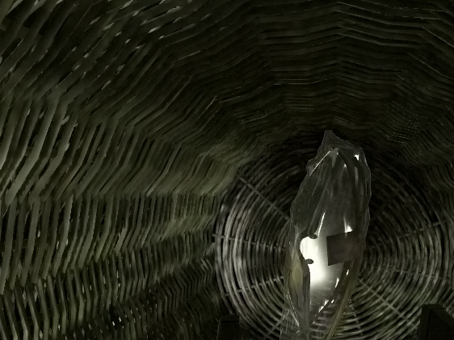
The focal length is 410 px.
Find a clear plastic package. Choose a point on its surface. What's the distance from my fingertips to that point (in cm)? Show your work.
Where the fingertips would meet: at (329, 322), depth ≈ 16.7 cm
Clear plastic package: at (334, 182), depth ≈ 24.7 cm
Ahead = object depth - fingertip depth = 24.7 - 16.7 = 8.0 cm
Right of the fingertips ≈ 1.7 cm
Down from the fingertips ≈ -6.7 cm
Straight-line distance = √(ahead² + right² + down²) = √(8.0² + 1.7² + (-6.7)²) = 10.6 cm
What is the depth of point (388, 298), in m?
0.292
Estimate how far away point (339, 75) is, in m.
0.183
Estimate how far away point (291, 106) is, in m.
0.223
